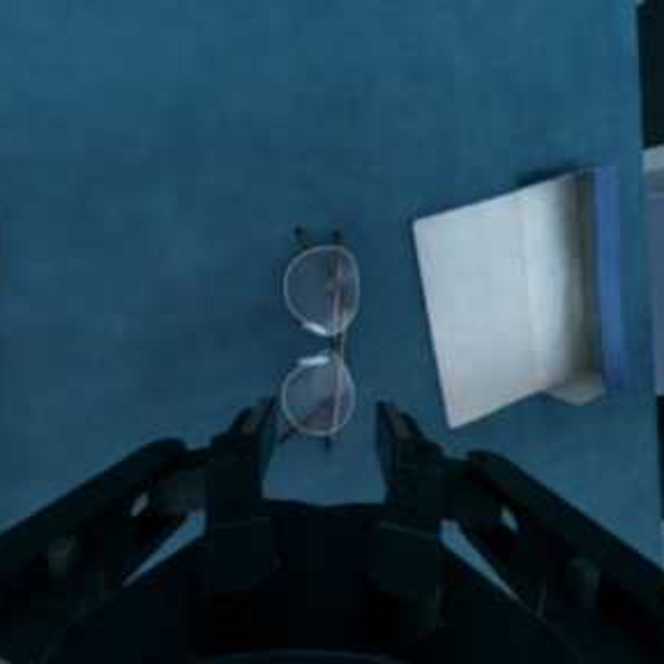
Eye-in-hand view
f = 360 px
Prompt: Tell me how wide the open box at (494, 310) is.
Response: 13.8 cm

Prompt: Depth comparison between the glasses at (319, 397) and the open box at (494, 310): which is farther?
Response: The open box

